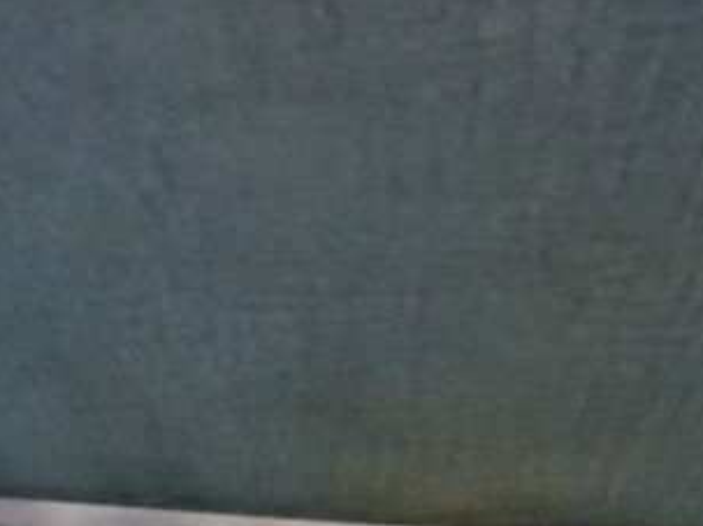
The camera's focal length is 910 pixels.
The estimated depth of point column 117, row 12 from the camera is 16.5 cm.
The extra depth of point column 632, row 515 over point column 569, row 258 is 11.0 cm.
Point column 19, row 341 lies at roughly 25.8 cm from the camera.
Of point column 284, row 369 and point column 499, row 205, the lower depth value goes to point column 499, row 205.
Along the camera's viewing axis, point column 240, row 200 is 20.5 cm out.
